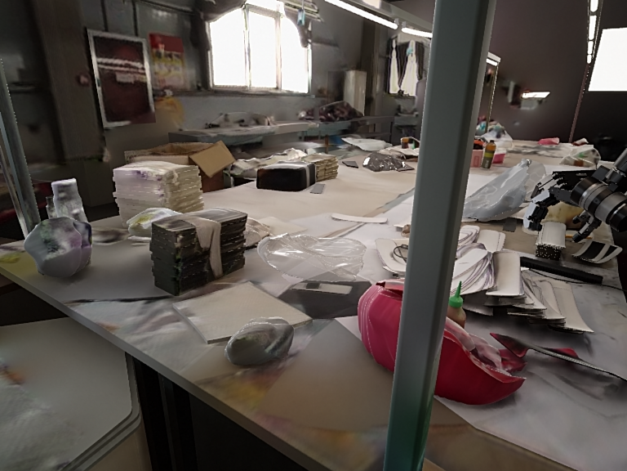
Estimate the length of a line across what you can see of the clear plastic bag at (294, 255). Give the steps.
True span: about 33.1 cm
Endpoints: (258, 253), (363, 261)
Span in the image = sqrt((363 - 258)^2 + (261 - 253)^2) = 105 px
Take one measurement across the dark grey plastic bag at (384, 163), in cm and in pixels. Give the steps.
True span: about 31.1 cm
Endpoints: (364, 159), (404, 168)
Span in the image = sqrt((404 - 364)^2 + (168 - 159)^2) = 41 px
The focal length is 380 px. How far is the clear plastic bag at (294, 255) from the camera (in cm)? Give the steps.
Distance = focal length * true span / span in the image = 380 * 33.1 / 105 = 119.8 cm
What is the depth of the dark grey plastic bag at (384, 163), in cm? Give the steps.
Distance = focal length * true span / span in the image = 380 * 31.1 / 41 = 288.2 cm
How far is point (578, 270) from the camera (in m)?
1.19
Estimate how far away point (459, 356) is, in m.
0.69
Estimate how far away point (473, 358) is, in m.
0.72
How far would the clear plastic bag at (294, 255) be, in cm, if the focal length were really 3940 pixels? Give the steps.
Distance = focal length * true span / span in the image = 3940 * 33.1 / 105 = 1242.0 cm
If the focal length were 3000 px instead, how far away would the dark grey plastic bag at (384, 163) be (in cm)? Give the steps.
Distance = focal length * true span / span in the image = 3000 * 31.1 / 41 = 2275.6 cm
